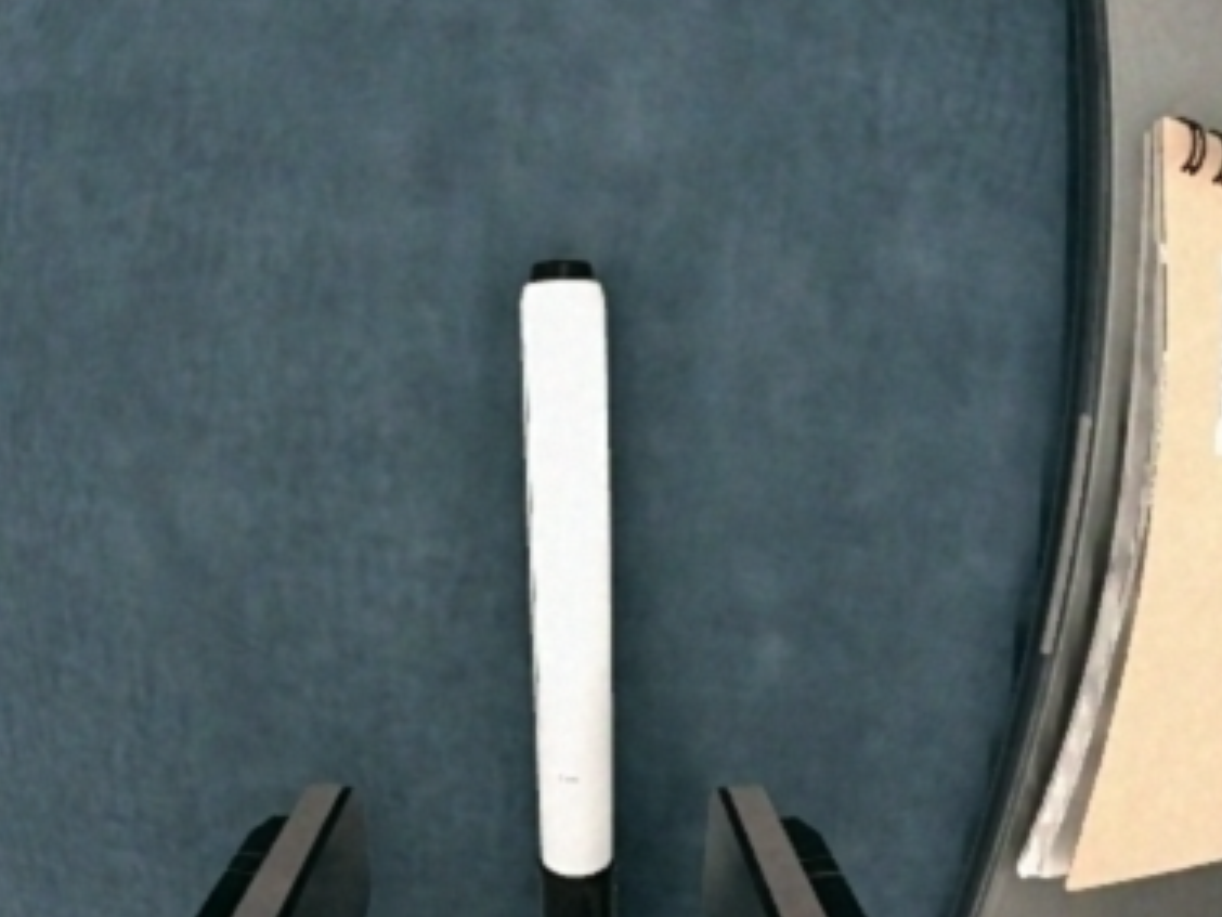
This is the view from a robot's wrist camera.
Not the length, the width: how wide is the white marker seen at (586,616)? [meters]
Approximately 0.014 m.

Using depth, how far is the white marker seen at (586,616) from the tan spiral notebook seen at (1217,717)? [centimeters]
The distance is about 13.1 cm.

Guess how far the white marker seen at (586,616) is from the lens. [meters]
Roughly 0.146 m from the viewpoint.

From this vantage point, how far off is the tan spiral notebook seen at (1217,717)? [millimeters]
131 mm.

